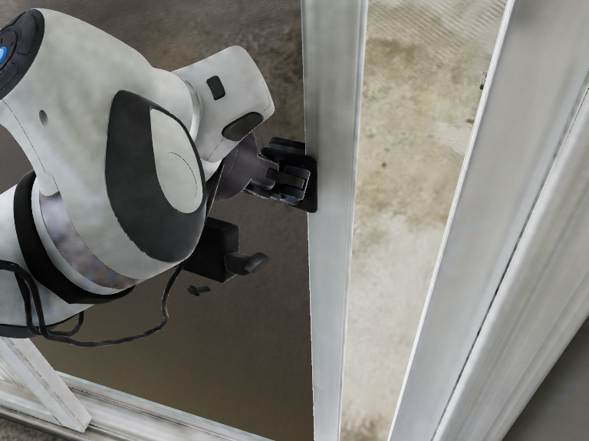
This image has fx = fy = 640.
The distance of the surface at <405, 270> from the surface at <422, 55> is about 100.5 cm.
The distance from the surface at <394, 58> to the surface at <327, 344> is 176.5 cm.
In this image, the depth of the surface at <327, 344> is roughly 94.5 cm.
Of the pair the surface at <403, 403> and the surface at <394, 58>, the one farther out is the surface at <394, 58>.
